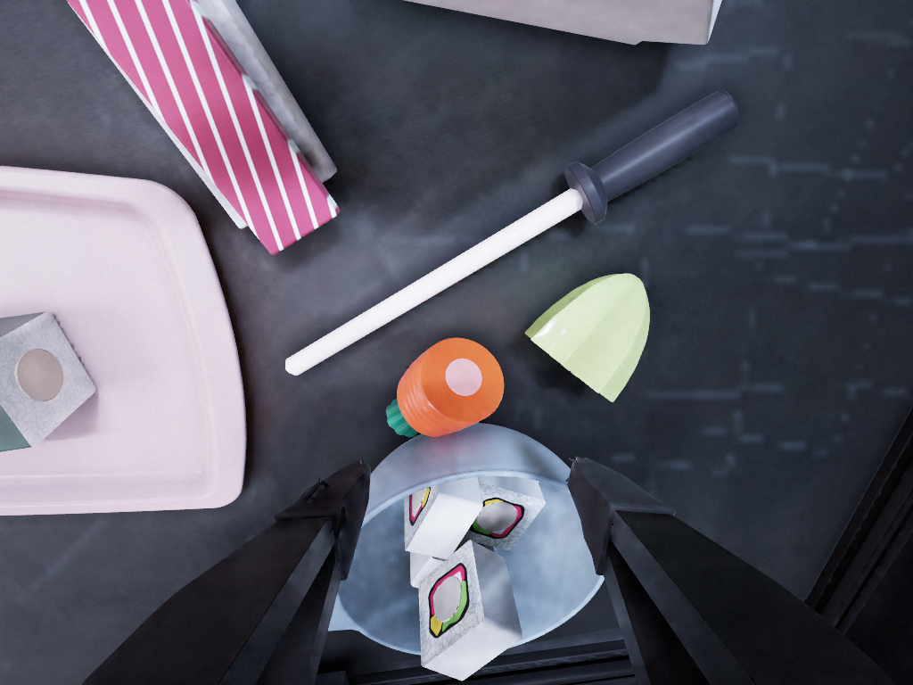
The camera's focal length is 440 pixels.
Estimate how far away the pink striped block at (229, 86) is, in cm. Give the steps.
Physical size ≈ 3.8 cm
Opposite edges: (167, 134), (269, 57)
Size in the image = √((269 − 167)² + (134 − 57)²) = 128 px
Depth = focal length × physical size / size in the image = 440 × 3.8 / 128 = 13.1 cm
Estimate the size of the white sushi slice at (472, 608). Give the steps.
Physical size ≈ 4.2 cm
Opposite edges: (419, 620), (514, 599)
Size in the image = √((514 − 419)² + (620 − 599)²) = 97 px
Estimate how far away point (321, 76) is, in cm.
14.7
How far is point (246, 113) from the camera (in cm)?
12.5
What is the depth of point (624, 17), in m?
0.120
